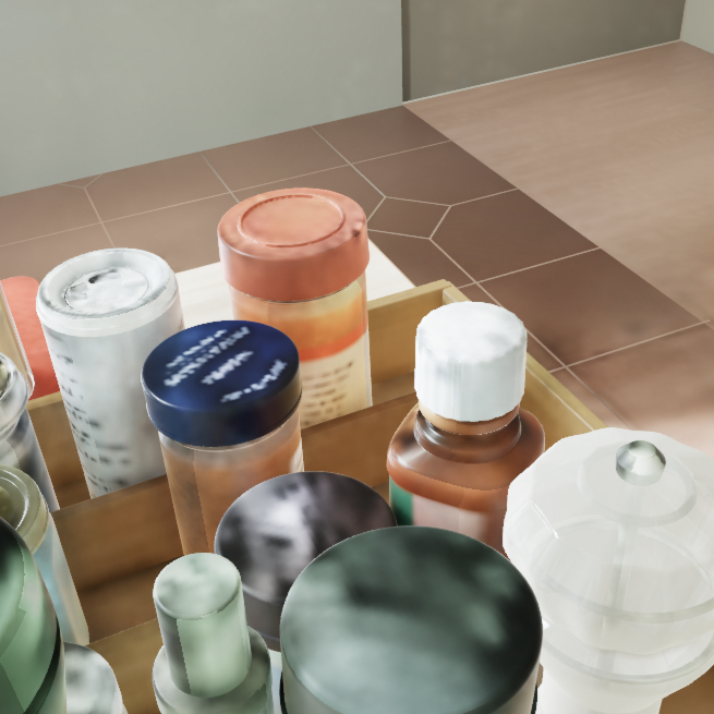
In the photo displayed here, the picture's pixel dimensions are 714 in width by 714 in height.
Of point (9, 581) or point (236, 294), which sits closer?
point (9, 581)

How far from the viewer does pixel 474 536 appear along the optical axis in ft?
0.879

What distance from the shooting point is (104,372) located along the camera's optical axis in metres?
0.335

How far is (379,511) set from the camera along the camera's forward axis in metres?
0.272

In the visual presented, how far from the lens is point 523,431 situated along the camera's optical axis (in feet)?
0.891

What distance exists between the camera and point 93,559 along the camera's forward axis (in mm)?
367

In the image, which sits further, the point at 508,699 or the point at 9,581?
the point at 508,699

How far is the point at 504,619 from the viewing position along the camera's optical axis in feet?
0.621

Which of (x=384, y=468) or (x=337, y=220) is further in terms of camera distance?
(x=384, y=468)

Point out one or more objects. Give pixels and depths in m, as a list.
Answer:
- pale green container (190,684): 0.189 m
- dark green cylindrical container (458,648): 0.184 m

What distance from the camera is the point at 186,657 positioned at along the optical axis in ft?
0.604

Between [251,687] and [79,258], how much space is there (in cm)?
20.7

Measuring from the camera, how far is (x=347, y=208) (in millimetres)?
369

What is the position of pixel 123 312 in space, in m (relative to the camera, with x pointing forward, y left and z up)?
(0.326, 0.078, 0.015)

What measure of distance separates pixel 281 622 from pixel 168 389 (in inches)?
4.78

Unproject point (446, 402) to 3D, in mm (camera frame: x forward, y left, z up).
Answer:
(251, -23, -12)

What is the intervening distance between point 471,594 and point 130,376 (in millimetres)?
181

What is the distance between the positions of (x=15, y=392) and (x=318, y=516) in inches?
5.19
